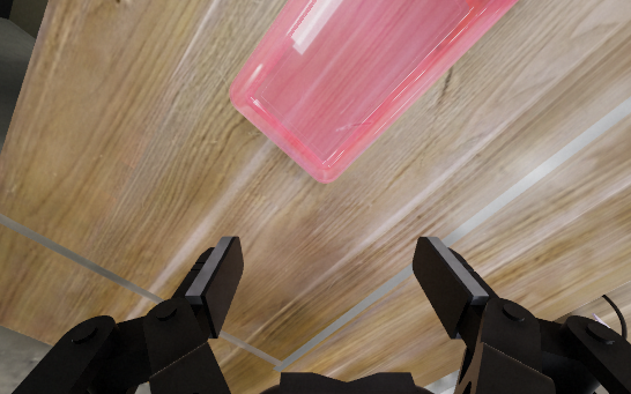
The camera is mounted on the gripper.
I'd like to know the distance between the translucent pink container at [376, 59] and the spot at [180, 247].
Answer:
313 millimetres.
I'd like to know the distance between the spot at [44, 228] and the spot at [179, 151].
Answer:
223 millimetres.
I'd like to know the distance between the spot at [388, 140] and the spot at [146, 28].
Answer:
254 millimetres.
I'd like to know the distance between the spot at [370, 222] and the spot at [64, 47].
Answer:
359 millimetres.
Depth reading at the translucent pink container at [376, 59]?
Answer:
171 millimetres.
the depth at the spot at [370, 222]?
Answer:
291 millimetres.
